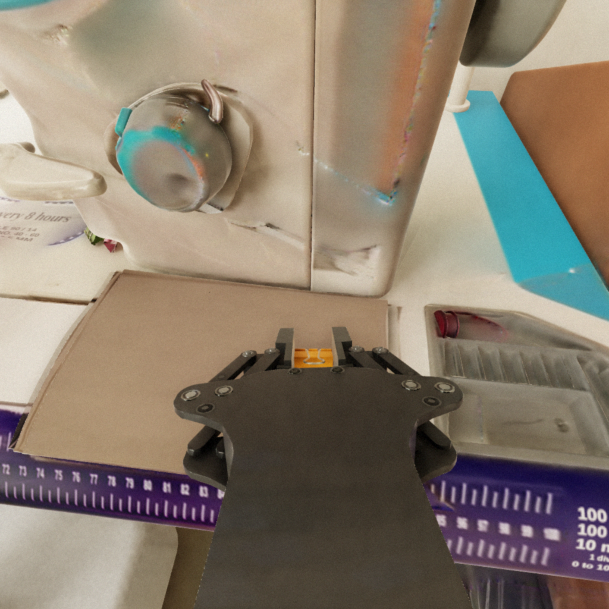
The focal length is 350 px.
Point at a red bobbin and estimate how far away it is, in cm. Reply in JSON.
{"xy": [449, 325], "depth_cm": 22.3}
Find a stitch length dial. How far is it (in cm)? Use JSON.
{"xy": [160, 144], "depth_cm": 13.7}
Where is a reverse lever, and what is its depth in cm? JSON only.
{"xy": [84, 182], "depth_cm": 16.4}
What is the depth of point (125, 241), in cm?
23.9
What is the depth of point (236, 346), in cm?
21.2
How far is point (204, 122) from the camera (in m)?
0.145
